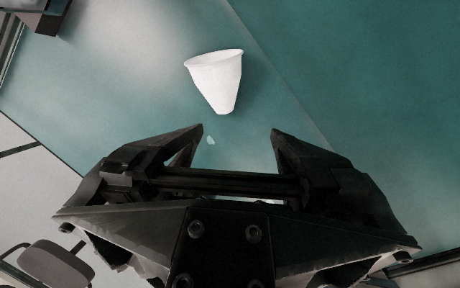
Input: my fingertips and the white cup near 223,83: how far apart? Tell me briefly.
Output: That's about 74mm.
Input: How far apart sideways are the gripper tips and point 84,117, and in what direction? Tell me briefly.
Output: Probably 307mm to the left.
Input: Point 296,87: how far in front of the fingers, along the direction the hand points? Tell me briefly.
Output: Roughly 121mm ahead of the tips.
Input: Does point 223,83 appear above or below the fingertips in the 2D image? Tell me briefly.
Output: Point 223,83 appears above the fingertips in the 2D image.
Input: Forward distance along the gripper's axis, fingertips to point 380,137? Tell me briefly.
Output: 93mm more.
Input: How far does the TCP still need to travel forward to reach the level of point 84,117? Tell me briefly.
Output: Estimated 122mm.
